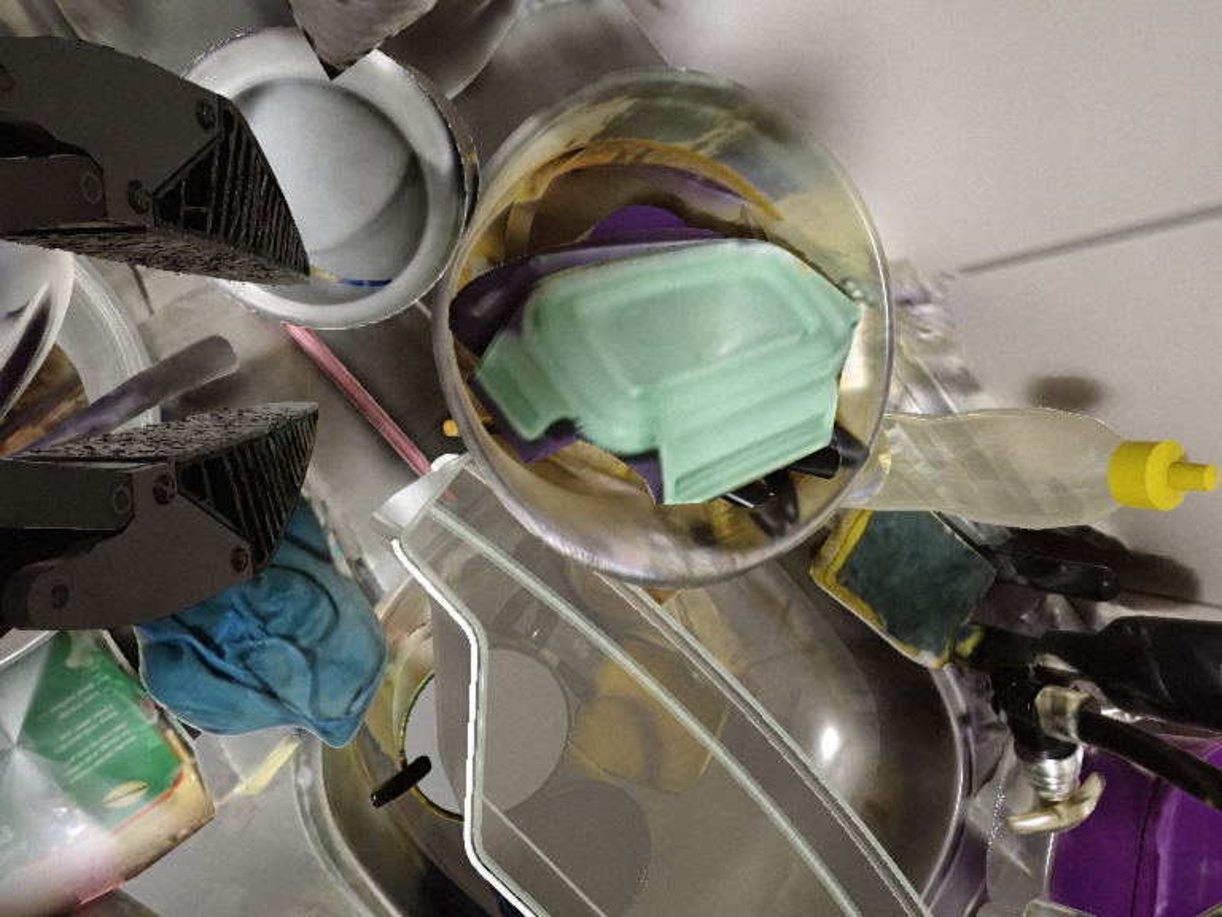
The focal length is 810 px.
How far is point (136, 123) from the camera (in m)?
0.116
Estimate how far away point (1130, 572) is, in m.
0.529
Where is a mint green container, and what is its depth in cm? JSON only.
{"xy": [726, 327], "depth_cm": 37.6}
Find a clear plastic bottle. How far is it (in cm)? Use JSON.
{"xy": [912, 467], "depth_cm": 41.2}
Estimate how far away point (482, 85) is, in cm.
43.0
